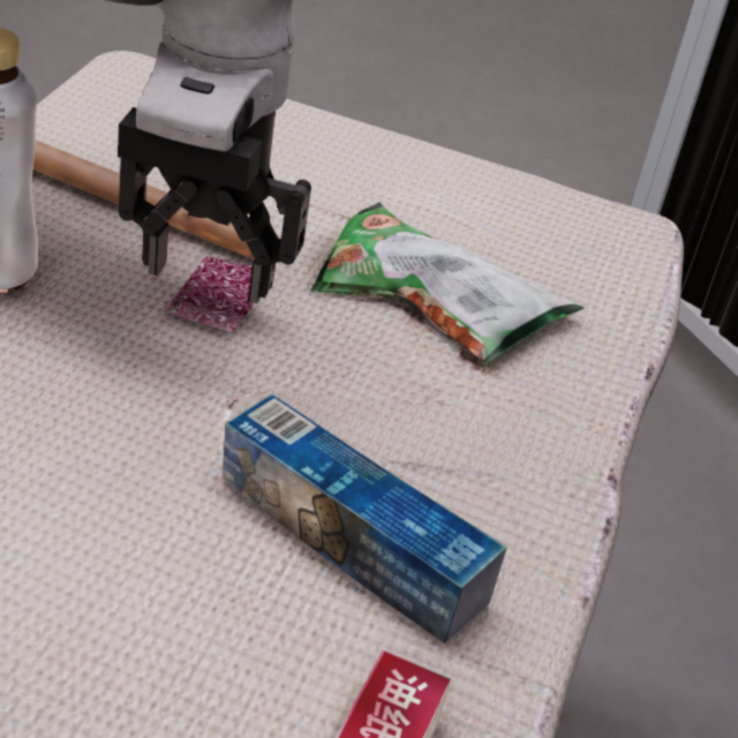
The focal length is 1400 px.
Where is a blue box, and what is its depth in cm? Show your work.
Location: (363, 529)
Endpoints: (229, 422), (488, 604)
Size in the image = sqrt((488 - 229)**2 + (604 - 422)**2) = 317 px
True size ~ 20.1 cm
Depth = focal length * true size / size in the image = 1400 * 20.1 / 317 = 88.8 cm
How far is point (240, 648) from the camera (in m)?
0.829
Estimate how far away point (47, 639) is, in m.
0.814
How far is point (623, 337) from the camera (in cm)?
112.8
